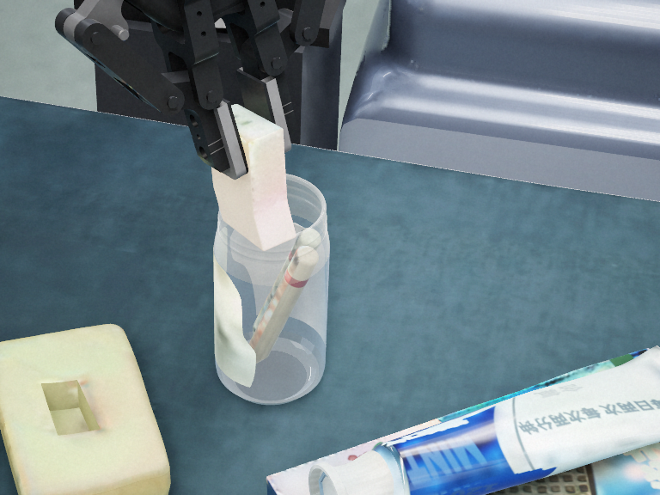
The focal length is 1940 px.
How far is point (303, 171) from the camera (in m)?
1.14
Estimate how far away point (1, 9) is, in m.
2.62
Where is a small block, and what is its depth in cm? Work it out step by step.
Position in the image: (265, 202)
Edge pixels: (241, 106), (259, 248)
Apparent size = sqrt((259 - 241)^2 + (248 - 106)^2) = 143 px
Physical size ≈ 6.4 cm
Distance from the camera = focal length * physical size / apparent size = 1940 * 6.4 / 143 = 86.8 cm
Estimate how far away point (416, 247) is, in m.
1.09
